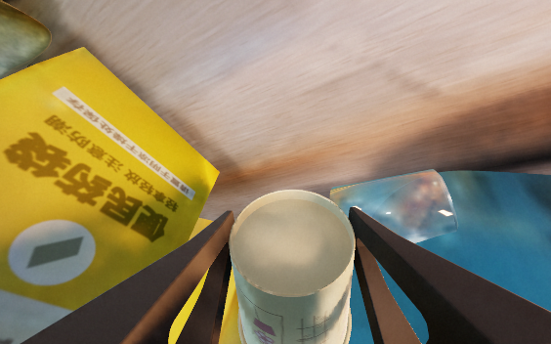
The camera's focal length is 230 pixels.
Depth estimate for the cream paper cup @ x=298, y=306, please. Measure in meters. -> Approximately 0.086 m
What's the length of the vector from the cream paper cup @ x=298, y=306 to the spot at pixel x=393, y=263, in meters? -> Approximately 0.039 m
Need depth of the spot at pixel x=263, y=219 from the camera. Measure in meters. -> Approximately 0.120 m
How far does the spot at pixel x=16, y=44 sit from the spot at pixel x=291, y=309, in meters? -> Approximately 0.204 m
I'm checking: the spot at pixel x=16, y=44 further than 0.074 m from the camera? Write 1 for yes and 0 for no. -> 1
Depth check: is the spot at pixel x=393, y=263 in front of the spot at pixel x=92, y=141 from the camera's point of view? Write 1 for yes and 0 for no. -> 1
What's the distance to the spot at pixel x=43, y=124 from the camera position, in meters? -> Approximately 0.128 m
In this picture, how far from the camera is the spot at pixel x=261, y=321, in meters? -> Approximately 0.101 m
